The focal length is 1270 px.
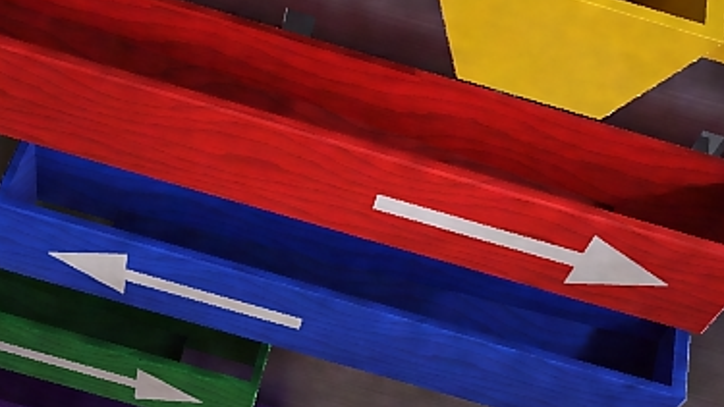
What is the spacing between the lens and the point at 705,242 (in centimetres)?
28.1

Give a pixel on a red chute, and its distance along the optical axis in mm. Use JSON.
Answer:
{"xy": [580, 195], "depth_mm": 314}

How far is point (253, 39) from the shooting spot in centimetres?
29.2

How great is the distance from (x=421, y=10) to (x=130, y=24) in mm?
70

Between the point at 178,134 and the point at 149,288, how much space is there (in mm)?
73

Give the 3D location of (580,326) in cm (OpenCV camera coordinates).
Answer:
(6.2, 3.5, 36.0)

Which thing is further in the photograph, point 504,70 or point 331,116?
point 331,116

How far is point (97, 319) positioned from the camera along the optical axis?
41.3 cm

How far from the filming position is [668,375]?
13.41 inches

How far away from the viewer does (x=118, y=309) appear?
41.1cm

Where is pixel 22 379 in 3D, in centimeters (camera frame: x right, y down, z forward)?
(-12.5, 6.5, 46.6)

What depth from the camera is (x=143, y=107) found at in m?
0.280

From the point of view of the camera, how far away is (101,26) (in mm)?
299

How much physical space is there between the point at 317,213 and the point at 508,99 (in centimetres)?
5.2

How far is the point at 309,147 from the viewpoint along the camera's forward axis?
279mm

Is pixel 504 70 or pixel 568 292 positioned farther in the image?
pixel 568 292

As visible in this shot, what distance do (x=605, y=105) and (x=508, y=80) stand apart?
20 millimetres
